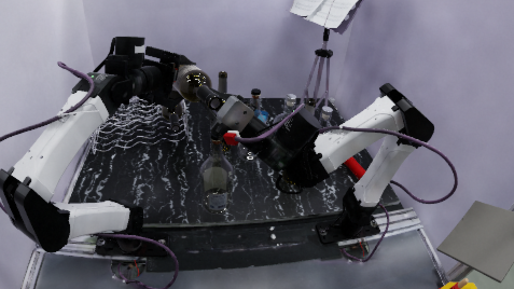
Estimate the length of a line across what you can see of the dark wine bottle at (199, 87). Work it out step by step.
True span ≈ 7.0 cm
Edges: (194, 102), (205, 72)
Apparent span = √((205 - 194)² + (102 - 72)²) = 32 px
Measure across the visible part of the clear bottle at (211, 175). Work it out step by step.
True span ≈ 8.7 cm
Edges: (199, 175), (233, 175)
Apparent span = 233 - 199 = 34 px
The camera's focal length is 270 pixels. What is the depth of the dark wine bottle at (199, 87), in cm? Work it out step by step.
Depth = focal length × true span / apparent span = 270 × 7.0 / 32 = 59.1 cm
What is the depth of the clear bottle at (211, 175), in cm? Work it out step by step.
Depth = focal length × true span / apparent span = 270 × 8.7 / 34 = 69.1 cm
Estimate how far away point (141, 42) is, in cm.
46.5
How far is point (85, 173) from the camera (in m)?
0.868
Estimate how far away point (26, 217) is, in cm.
28.7
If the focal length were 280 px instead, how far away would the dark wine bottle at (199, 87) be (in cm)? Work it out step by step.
Depth = focal length × true span / apparent span = 280 × 7.0 / 32 = 61.2 cm
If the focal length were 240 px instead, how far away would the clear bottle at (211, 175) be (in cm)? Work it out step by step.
Depth = focal length × true span / apparent span = 240 × 8.7 / 34 = 61.4 cm
